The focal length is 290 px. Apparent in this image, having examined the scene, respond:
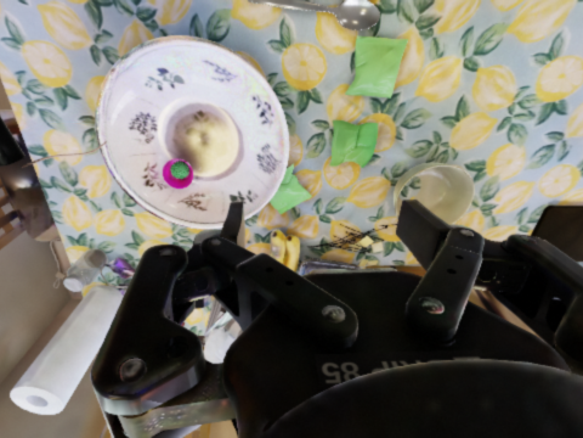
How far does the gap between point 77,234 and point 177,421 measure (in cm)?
77.7

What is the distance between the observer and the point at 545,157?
623 mm

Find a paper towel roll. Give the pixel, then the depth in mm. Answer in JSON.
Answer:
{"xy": [50, 386], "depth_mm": 532}

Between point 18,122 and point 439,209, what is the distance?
867 millimetres

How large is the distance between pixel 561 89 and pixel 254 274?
718 millimetres

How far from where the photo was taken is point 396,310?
0.09 m

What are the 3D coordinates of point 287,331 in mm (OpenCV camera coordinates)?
(-2, 30, 79)

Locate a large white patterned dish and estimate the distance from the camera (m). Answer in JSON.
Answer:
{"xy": [236, 139], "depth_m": 0.563}

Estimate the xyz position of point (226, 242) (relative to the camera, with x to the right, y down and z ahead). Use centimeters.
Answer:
(-2.6, 0.9, 11.2)

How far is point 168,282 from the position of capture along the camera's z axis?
92 mm

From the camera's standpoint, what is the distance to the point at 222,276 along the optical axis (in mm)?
116

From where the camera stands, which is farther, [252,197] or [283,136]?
[252,197]

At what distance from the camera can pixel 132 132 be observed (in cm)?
52.9

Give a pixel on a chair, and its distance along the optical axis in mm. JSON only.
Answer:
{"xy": [28, 190], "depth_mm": 859}

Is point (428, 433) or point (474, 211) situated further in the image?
point (474, 211)

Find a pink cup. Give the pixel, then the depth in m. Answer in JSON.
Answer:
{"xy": [165, 168], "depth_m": 0.556}

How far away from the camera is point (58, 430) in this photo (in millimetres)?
1080

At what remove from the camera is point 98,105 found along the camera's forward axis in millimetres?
467

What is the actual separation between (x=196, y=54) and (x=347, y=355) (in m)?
0.51

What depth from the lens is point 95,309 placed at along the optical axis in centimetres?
68.7

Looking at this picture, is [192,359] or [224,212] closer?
[192,359]
